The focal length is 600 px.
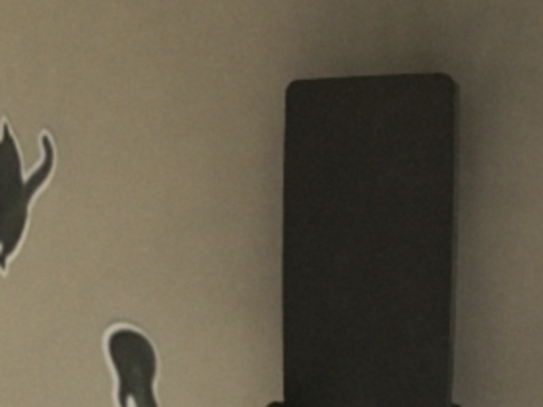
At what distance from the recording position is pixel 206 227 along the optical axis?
0.497 ft

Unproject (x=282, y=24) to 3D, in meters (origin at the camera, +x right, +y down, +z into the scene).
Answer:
(0.002, -0.043, 0.141)

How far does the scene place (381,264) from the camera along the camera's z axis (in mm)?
94

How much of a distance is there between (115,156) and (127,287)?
37 millimetres

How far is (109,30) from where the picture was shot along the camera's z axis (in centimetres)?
16.8

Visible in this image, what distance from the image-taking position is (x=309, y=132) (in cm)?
10.0

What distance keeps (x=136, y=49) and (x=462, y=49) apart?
0.090m

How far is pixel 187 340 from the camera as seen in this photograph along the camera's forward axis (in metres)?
0.155

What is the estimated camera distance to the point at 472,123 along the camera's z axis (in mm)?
119

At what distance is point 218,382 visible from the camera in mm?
151

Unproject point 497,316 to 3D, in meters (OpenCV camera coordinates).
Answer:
(0.047, 0.024, 0.117)

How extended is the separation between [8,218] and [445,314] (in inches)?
6.13

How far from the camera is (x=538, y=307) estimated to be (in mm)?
113

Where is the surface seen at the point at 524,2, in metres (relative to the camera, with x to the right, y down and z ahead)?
(0.052, -0.043, 0.113)

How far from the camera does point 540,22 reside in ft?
0.367
